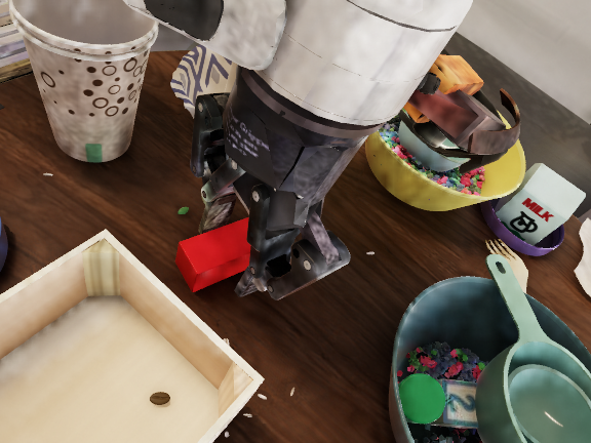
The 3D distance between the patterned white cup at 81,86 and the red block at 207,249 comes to 5.4 inches.
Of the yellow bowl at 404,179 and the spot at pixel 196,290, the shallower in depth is the spot at pixel 196,290.
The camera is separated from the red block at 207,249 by 13.1 inches.
